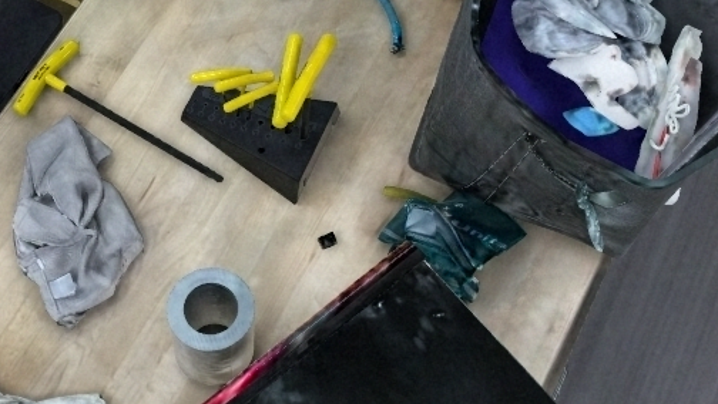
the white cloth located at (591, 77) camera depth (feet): 4.8
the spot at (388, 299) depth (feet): 4.1
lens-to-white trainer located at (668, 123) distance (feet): 4.7
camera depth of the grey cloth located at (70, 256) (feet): 5.0
